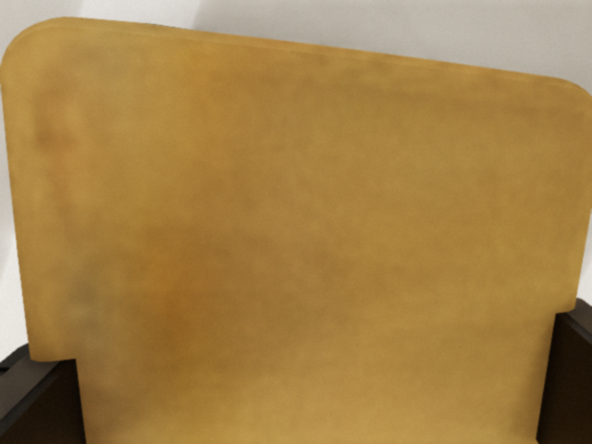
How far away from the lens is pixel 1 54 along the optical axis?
0.107 meters

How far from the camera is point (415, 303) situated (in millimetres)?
71

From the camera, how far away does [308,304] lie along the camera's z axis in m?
0.068

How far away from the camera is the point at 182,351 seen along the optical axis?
0.065m

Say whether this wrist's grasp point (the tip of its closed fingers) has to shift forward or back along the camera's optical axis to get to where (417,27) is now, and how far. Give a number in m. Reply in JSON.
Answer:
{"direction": "forward", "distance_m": 0.031}

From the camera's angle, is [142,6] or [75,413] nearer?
[75,413]

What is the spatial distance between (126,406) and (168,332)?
0.45 inches

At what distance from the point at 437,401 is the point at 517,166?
3.6 cm

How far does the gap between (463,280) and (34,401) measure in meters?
0.055

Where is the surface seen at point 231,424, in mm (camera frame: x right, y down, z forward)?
(-9, 28, 70)

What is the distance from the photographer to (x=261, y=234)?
0.210ft

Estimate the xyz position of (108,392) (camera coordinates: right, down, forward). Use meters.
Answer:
(-0.024, 0.022, 0.064)

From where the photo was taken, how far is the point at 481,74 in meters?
0.064

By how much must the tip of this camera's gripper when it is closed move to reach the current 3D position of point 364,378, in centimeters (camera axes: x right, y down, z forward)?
(0.4, 0.0, -1.3)

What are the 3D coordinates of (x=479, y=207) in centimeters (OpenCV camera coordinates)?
(2.4, -0.2, 6.8)

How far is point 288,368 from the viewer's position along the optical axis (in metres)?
0.070

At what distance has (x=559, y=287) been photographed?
74 millimetres

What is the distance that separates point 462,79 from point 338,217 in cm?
2.3

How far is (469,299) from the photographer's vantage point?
0.072 m

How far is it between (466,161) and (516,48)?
0.233 ft

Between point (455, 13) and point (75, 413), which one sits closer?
point (75, 413)

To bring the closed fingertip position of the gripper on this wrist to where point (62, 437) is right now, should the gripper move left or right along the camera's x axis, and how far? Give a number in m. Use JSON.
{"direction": "left", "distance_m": 0.033}

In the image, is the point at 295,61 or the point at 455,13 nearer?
the point at 295,61

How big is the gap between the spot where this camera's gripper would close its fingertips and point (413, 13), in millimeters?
78

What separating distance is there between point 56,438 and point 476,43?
0.374ft
